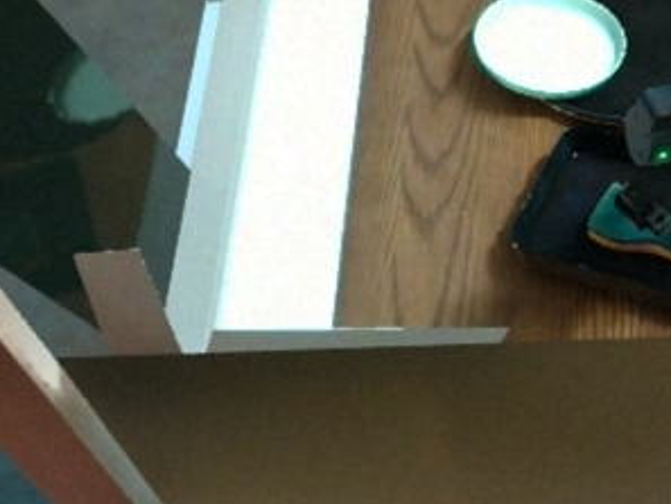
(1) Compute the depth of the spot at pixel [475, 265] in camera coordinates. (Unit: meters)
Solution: The range from the camera to the spot at pixel [475, 265] is 1.57m.
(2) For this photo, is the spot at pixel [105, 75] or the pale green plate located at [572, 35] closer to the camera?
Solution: Looking at the spot at pixel [105, 75] and the pale green plate located at [572, 35], what sits nearer the lens is the spot at pixel [105, 75].
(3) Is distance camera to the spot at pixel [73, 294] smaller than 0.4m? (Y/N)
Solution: N
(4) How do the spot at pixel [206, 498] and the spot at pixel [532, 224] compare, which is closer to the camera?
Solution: For the spot at pixel [206, 498] versus the spot at pixel [532, 224], closer to the camera is the spot at pixel [206, 498].
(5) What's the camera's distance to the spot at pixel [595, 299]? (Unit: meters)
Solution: The camera sees the spot at pixel [595, 299] at a depth of 1.51m.
